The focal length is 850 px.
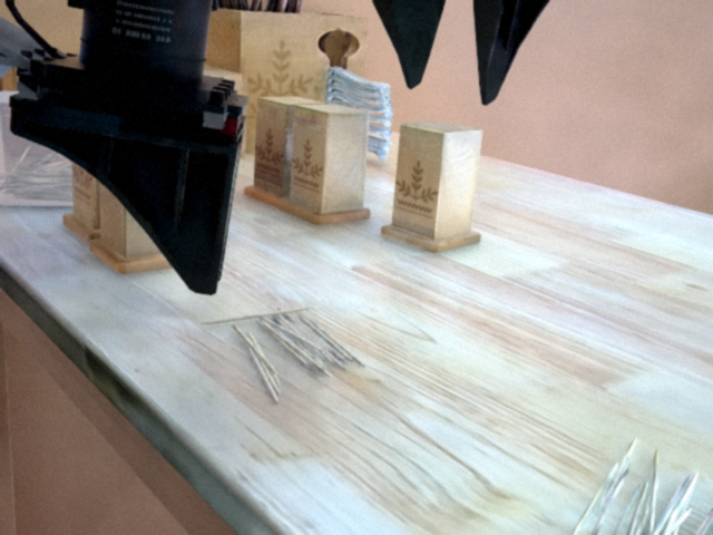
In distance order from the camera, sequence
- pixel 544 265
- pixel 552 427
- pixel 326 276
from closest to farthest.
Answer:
pixel 552 427
pixel 326 276
pixel 544 265

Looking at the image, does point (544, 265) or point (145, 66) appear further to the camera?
point (544, 265)

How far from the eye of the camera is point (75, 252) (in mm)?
549

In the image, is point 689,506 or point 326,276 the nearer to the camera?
point 689,506

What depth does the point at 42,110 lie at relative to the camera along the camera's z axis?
0.373m

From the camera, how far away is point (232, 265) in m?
0.546

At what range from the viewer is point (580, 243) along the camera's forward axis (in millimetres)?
661

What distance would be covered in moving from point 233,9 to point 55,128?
53.5 cm

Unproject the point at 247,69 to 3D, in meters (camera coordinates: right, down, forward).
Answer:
(-0.113, -0.205, 0.884)

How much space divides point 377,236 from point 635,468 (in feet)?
1.080

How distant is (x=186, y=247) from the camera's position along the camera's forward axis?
415 millimetres

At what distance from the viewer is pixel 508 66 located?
1.900 ft

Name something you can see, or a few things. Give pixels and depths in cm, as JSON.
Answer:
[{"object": "pale toothpick", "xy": [681, 503], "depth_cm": 30.7}, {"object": "wooden holder", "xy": [436, 197], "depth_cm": 60.0}]

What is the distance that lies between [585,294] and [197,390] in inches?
10.81

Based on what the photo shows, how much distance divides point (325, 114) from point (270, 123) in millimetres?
77

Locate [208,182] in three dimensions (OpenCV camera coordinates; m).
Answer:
(-0.070, -0.041, 0.406)

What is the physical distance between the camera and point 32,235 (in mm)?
576

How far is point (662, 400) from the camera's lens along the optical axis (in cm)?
40.0
